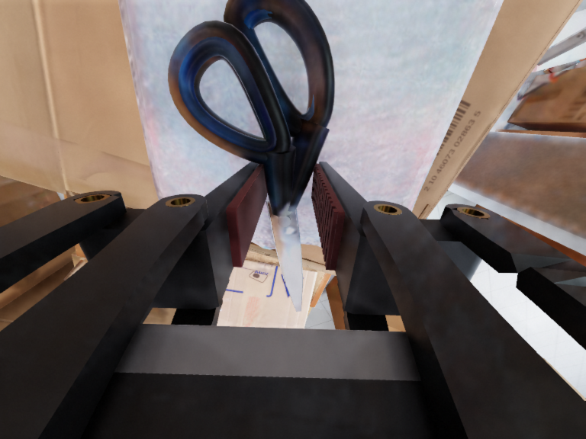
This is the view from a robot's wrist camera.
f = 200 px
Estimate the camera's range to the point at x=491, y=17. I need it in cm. About 12.5 cm
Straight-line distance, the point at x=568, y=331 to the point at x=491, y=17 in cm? About 19.2 cm
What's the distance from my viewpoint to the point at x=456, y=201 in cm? About 152.6 cm
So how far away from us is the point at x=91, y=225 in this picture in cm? About 3.9 cm
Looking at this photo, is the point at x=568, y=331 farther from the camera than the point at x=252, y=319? No
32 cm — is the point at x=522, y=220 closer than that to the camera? No
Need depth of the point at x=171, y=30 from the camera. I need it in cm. About 12.2 cm
